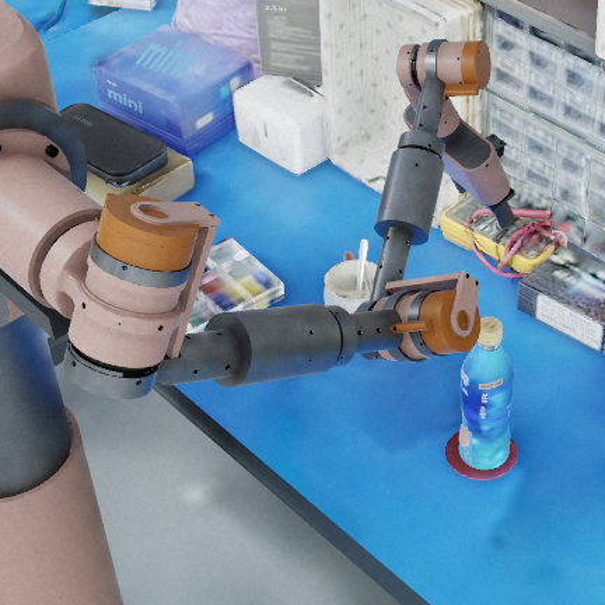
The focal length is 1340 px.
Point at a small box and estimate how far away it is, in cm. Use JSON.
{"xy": [579, 313], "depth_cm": 174.1}
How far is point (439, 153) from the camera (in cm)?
145.1
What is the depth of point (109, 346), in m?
1.03
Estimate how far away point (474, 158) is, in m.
1.60
